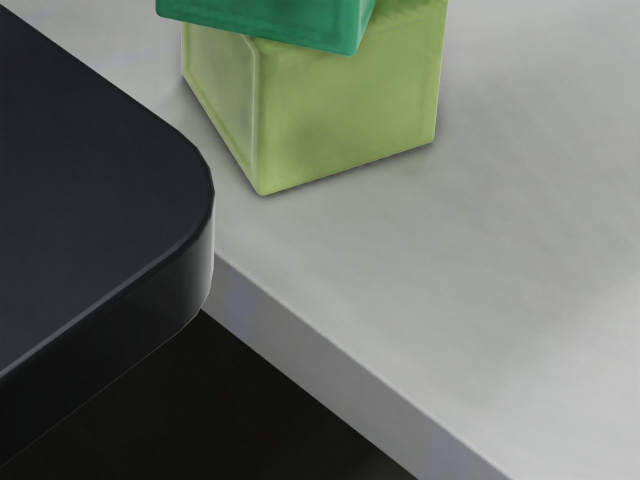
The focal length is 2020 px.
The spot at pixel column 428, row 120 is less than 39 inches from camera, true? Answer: Yes
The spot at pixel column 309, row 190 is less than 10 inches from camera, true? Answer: No
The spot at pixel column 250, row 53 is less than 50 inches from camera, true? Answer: Yes
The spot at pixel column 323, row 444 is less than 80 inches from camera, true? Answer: Yes
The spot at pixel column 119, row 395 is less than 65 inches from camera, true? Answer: Yes
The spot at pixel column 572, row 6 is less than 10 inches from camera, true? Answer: No
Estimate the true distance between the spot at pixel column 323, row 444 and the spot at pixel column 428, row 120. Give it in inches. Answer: The spot at pixel column 323, row 444 and the spot at pixel column 428, row 120 sit about 28.3 inches from each other.
